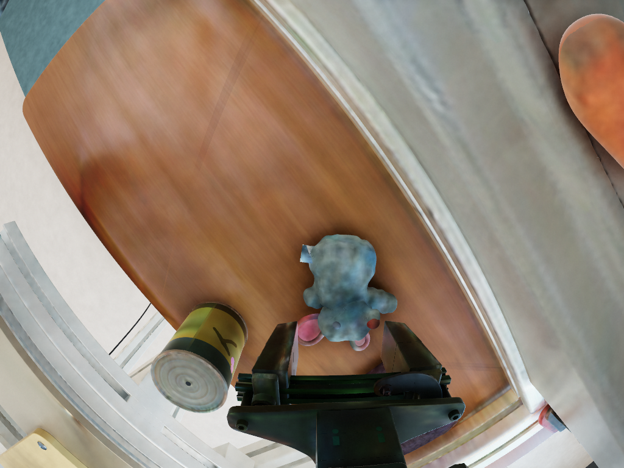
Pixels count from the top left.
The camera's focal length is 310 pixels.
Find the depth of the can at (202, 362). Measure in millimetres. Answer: 133
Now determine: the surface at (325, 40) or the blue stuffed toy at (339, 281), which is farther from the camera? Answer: blue stuffed toy at (339, 281)
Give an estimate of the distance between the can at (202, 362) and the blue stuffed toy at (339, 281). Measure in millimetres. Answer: 80
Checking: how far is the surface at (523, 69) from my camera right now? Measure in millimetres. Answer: 65
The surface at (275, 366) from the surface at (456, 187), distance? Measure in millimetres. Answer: 102
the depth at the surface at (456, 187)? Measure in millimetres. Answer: 106
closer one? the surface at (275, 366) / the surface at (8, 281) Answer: surface at (275, 366)
